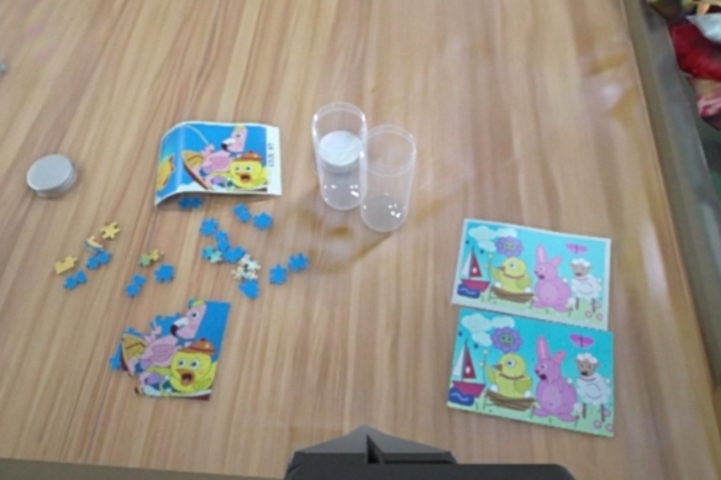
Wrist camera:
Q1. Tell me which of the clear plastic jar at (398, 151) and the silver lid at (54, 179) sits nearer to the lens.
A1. clear plastic jar

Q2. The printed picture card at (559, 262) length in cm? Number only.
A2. 15.7

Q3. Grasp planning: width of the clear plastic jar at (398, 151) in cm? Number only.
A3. 5.2

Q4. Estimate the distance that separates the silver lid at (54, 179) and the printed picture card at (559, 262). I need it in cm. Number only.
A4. 59.4

